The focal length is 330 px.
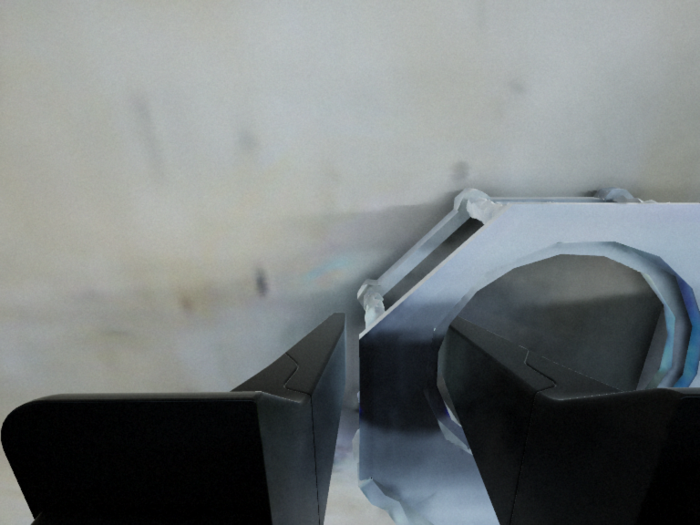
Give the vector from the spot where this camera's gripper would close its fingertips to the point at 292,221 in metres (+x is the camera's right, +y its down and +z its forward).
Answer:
(-0.033, -0.035, 0.002)

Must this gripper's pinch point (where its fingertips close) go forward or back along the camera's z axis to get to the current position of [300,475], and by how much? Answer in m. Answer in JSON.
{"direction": "back", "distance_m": 0.058}

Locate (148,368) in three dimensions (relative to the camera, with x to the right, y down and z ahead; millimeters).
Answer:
(-79, 42, 131)

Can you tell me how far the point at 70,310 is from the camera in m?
0.123

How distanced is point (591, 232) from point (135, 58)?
0.426 feet

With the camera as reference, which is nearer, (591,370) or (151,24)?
(151,24)

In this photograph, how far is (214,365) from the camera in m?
0.130

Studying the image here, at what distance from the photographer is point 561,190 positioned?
108mm

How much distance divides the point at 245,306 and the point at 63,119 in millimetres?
81

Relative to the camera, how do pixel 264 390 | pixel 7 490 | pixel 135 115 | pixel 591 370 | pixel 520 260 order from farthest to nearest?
pixel 7 490, pixel 591 370, pixel 135 115, pixel 520 260, pixel 264 390

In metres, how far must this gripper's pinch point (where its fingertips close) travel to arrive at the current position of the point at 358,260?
0.025

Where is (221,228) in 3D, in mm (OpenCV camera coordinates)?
(-43, -12, 113)

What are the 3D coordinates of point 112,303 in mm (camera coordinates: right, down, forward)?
(-87, 15, 122)

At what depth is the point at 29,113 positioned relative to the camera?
0.102m

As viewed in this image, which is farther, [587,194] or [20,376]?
[20,376]

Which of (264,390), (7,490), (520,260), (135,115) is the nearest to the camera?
(264,390)

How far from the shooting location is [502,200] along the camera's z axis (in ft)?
0.339

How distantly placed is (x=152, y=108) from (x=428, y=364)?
0.110 metres

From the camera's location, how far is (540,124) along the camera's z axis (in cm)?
10.2

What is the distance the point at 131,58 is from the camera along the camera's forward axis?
97mm

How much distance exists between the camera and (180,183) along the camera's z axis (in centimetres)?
10.8

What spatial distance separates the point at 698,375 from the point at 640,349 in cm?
4.6

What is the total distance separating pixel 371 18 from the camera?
9.4 cm

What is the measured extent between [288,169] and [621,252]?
93 millimetres

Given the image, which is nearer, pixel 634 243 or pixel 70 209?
pixel 634 243

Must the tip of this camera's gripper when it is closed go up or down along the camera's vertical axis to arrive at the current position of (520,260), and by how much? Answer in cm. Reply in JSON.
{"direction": "up", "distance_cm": 2.2}

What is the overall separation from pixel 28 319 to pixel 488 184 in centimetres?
17.2
